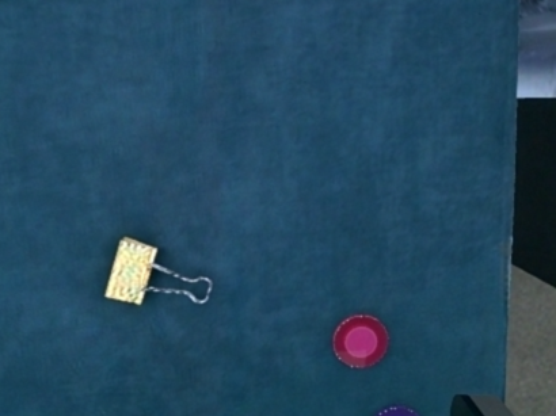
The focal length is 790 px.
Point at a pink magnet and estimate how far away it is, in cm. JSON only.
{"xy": [360, 335], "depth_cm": 43.5}
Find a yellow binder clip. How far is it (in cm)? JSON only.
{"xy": [122, 287], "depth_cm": 42.4}
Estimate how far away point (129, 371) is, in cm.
44.9
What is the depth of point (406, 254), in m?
0.432
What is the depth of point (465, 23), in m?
0.404
